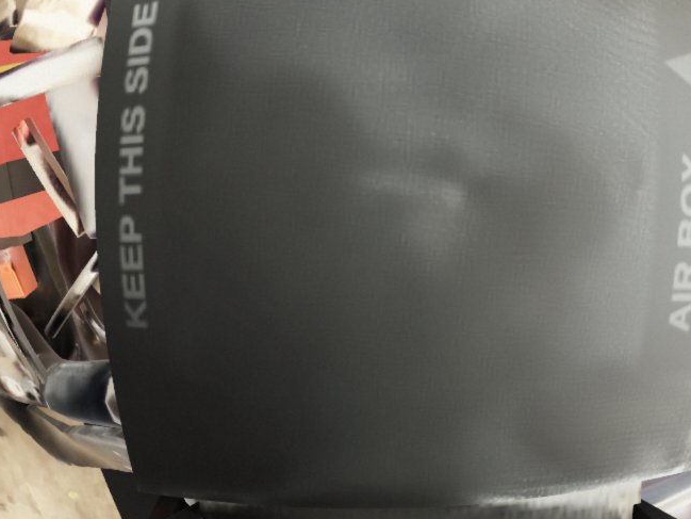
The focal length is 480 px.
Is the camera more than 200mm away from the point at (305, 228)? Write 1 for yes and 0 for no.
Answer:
0
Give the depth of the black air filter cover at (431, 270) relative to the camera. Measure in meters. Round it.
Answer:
0.07m
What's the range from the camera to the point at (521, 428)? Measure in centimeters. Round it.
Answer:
8cm
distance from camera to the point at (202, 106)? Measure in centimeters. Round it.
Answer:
7cm
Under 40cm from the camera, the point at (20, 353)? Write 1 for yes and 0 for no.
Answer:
1
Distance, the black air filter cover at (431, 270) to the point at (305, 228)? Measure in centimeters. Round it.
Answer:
2cm
